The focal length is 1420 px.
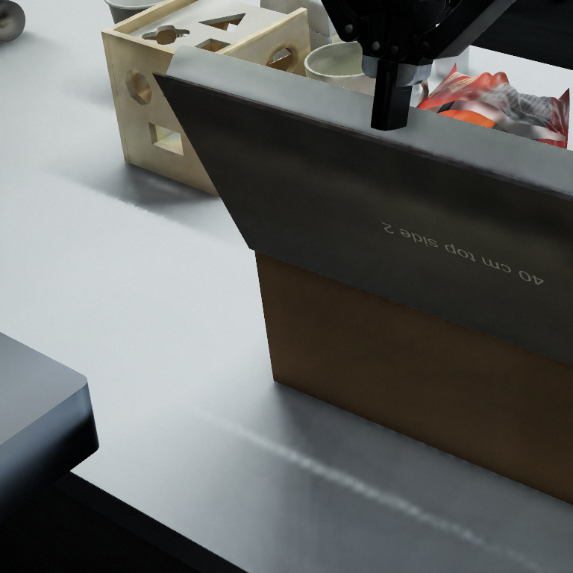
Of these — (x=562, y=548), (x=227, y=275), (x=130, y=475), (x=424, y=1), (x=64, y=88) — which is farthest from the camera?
(x=64, y=88)

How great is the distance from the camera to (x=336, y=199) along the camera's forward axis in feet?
2.963

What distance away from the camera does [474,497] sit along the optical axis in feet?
3.237

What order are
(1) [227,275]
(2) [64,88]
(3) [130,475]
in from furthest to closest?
(2) [64,88] → (1) [227,275] → (3) [130,475]

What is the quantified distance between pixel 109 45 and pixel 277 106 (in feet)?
1.840

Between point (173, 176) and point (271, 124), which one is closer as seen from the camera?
point (271, 124)

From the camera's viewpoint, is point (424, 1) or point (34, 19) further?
point (34, 19)

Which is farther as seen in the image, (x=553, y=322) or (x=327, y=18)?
(x=327, y=18)

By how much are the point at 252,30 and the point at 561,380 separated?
0.583 metres

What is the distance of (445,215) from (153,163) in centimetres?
62.7

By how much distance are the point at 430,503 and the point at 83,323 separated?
1.225 feet

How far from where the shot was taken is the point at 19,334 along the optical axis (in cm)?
120.7

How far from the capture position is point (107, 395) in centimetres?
112.4

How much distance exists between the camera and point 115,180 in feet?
4.650

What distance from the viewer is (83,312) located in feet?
4.022

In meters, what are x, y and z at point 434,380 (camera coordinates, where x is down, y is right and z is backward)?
(0.066, 0.104, -0.997)

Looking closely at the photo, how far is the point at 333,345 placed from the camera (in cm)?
105.0

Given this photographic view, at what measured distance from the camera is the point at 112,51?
1373 mm

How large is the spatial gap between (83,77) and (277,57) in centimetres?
26.0

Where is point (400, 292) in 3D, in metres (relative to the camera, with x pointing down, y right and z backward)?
(0.004, 0.077, -0.962)

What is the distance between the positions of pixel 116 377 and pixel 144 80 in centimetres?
39.6

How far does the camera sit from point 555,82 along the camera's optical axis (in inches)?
59.16

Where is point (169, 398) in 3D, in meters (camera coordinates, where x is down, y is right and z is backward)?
(0.088, -0.091, -1.113)
